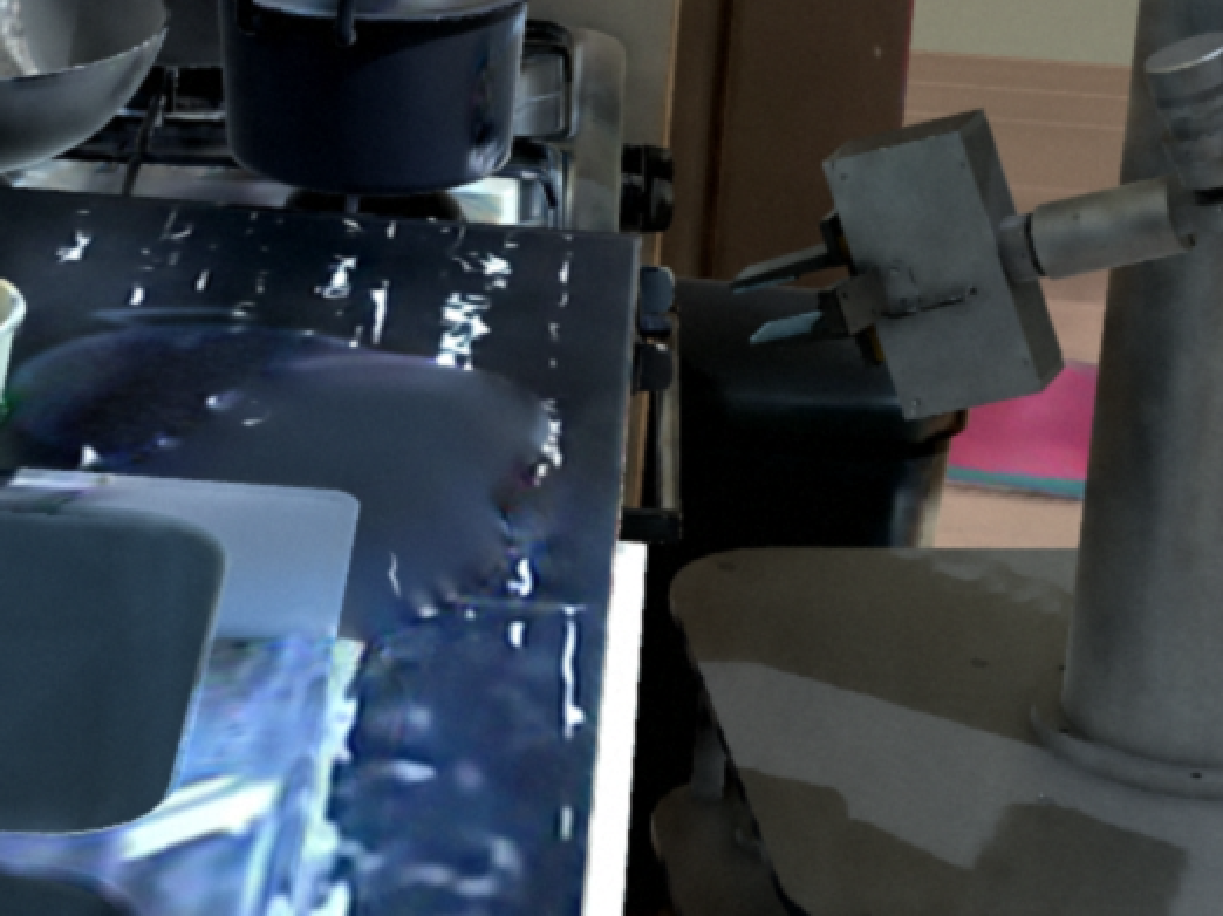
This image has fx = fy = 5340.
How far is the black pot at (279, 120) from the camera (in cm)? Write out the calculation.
Real size ≈ 15.8 cm
Edges: (222, 75), (515, 102)
Apparent size = √((515 - 222)² + (102 - 75)²) = 294 px
Distance = focal length × real size / apparent size = 5340 × 15.8 / 294 = 287.0 cm
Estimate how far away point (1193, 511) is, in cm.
305.9
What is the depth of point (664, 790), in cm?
373.9
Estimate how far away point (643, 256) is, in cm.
336.0
